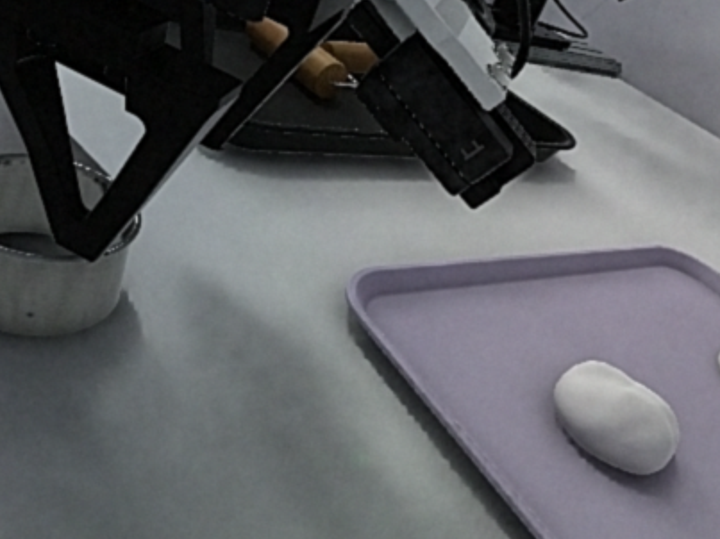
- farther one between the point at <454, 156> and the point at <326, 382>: point at <326, 382>
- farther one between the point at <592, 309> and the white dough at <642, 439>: point at <592, 309>
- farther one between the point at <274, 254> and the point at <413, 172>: point at <413, 172>
